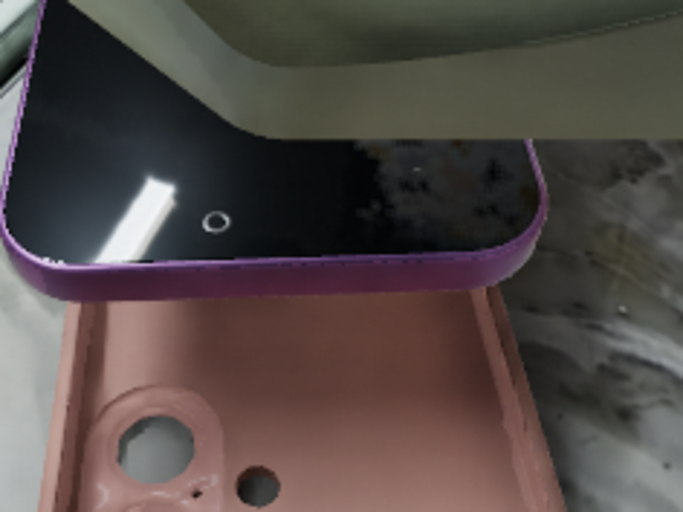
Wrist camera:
In this image, the depth of the spot at (418, 88) is roughly 2 centimetres.
Between the spot at (609, 345) and the spot at (316, 470), the lens is nearest to the spot at (316, 470).
In the real scene, the spot at (418, 88) and the spot at (360, 481) are separated by 12 centimetres, point to point.
The scene depth at the spot at (360, 481) is 13 centimetres.
In camera coordinates, the spot at (669, 238) has a depth of 17 centimetres.
Weighing the spot at (629, 273) against the spot at (53, 481) for camera distance, the nearer is the spot at (53, 481).
Taking depth into account, the spot at (669, 238) and the spot at (316, 470) are 9 centimetres apart.
